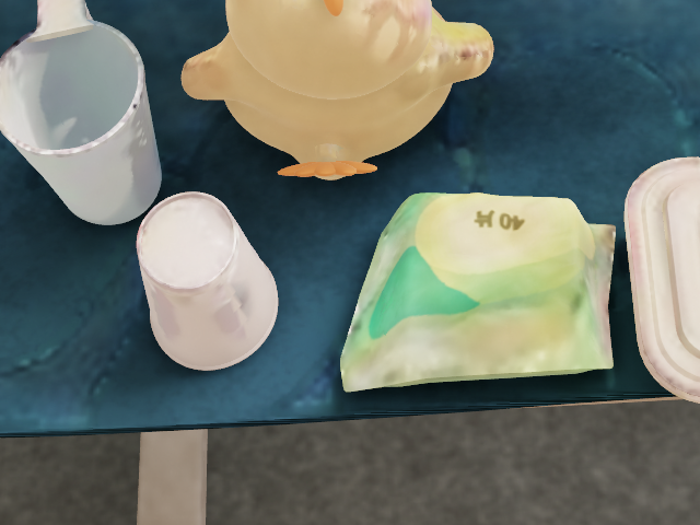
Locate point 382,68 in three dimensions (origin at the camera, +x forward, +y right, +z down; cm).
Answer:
(64.6, 1.5, -9.2)

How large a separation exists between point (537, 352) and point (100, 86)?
0.282 metres

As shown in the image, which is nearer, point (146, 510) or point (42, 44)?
point (42, 44)

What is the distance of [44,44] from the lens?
0.719 meters

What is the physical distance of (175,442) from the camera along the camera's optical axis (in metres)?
1.471

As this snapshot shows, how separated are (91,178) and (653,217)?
29.2 cm

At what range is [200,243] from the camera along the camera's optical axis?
674 millimetres

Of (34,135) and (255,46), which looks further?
(34,135)

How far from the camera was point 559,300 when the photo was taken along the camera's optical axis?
2.283 ft

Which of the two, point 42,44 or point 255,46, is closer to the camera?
point 255,46

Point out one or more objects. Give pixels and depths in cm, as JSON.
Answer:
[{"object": "yellow toy chick", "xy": [303, 102], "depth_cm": 69.0}, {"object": "white measuring cup", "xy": [80, 119], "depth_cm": 77.5}, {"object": "green tissue pack", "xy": [480, 293], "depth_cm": 70.2}]

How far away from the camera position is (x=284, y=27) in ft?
2.028

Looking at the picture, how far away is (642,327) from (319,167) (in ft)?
0.601

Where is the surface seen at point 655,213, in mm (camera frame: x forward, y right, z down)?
(693, 156, -25)

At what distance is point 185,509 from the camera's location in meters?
1.438

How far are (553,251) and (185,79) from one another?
0.709ft

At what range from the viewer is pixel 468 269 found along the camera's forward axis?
0.707 metres

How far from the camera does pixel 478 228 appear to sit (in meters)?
0.716
